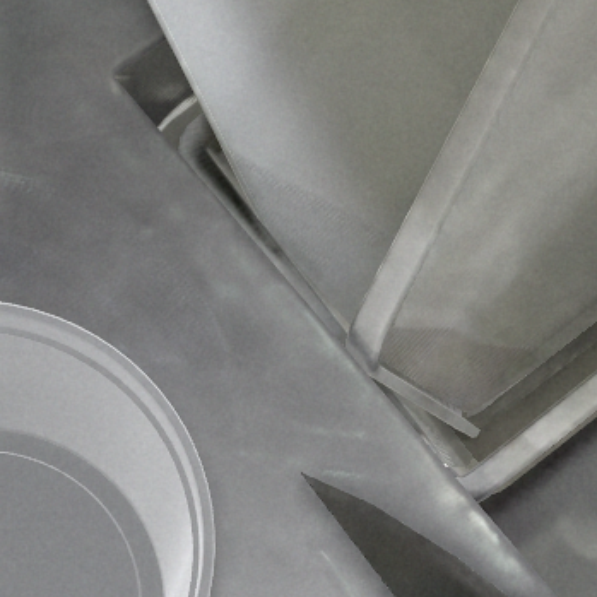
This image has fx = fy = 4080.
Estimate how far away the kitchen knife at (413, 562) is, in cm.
138.1
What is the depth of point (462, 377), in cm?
151.6
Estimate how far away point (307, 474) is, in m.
1.366
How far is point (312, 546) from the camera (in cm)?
135.8
